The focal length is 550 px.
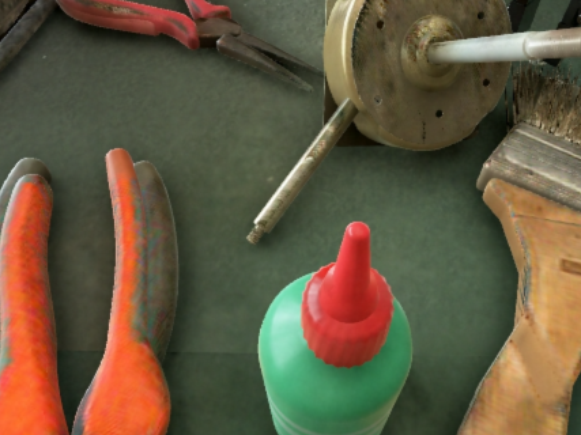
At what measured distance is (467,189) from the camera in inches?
9.01

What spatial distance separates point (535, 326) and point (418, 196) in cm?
7.3

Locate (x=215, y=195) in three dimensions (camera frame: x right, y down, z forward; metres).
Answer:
(-0.031, -0.009, 0.232)

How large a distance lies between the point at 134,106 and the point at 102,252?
7.7cm

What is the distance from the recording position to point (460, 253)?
21.2 centimetres

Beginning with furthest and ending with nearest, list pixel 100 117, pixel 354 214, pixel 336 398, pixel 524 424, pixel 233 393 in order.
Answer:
pixel 100 117
pixel 354 214
pixel 233 393
pixel 524 424
pixel 336 398

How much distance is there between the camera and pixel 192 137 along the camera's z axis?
249mm

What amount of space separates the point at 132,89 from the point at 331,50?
0.105 m

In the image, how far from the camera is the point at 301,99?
26.0 cm

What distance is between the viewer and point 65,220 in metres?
0.227

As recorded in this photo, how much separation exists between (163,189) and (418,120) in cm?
10.3

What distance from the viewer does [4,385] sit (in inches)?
6.82

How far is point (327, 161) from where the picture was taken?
24.0 cm

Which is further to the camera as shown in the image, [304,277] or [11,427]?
[11,427]

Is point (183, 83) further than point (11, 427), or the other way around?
point (183, 83)

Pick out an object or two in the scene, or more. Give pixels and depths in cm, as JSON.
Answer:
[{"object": "round metal motor", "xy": [370, 76], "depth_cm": 20.5}, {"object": "orange pliers", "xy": [17, 242], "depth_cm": 20.1}]

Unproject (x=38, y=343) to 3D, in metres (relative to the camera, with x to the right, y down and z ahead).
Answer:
(-0.079, 0.040, 0.182)

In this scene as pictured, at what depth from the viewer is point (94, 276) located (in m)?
0.213
